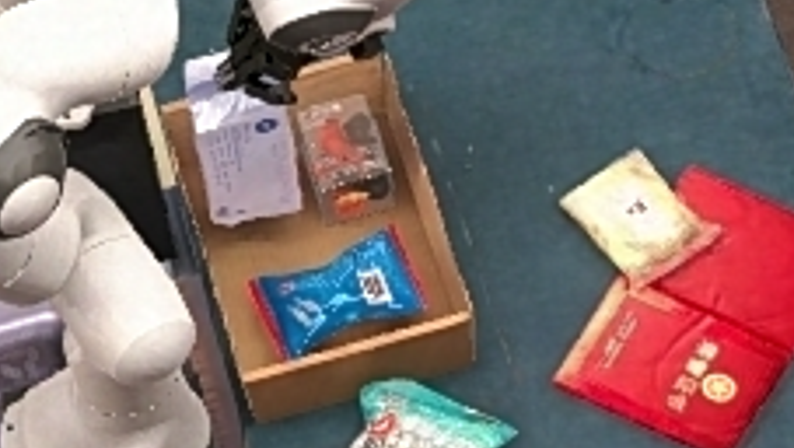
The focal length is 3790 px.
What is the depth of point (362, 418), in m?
4.11
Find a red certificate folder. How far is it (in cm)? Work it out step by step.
Location: (708, 372)
Edges: (655, 280), (790, 365)
Size in the image = √((790 - 655)² + (365 - 280)²) = 160 px
True size ≈ 18.2 cm
Distance = focal length × true size / size in the image = 3790 × 18.2 / 160 = 431.1 cm
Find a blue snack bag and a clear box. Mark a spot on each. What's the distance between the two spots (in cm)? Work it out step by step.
Blue snack bag: pixel (344, 285), depth ≈ 411.9 cm
Clear box: pixel (348, 127), depth ≈ 420.0 cm
Offset across the image ≈ 17.7 cm
Depth offset = 420.0 - 411.9 = 8.1 cm
Straight-line distance = √(offset across the image² + depth offset²) = √(17.7² + 8.1²) = 19.5 cm
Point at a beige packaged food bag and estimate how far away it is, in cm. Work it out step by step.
Location: (645, 236)
Edges: (602, 171), (681, 262)
Size in the image = √((681 - 602)² + (262 - 171)²) = 121 px
True size ≈ 14.1 cm
Distance = focal length × true size / size in the image = 3790 × 14.1 / 121 = 441.6 cm
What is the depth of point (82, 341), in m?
3.75
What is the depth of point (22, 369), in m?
4.18
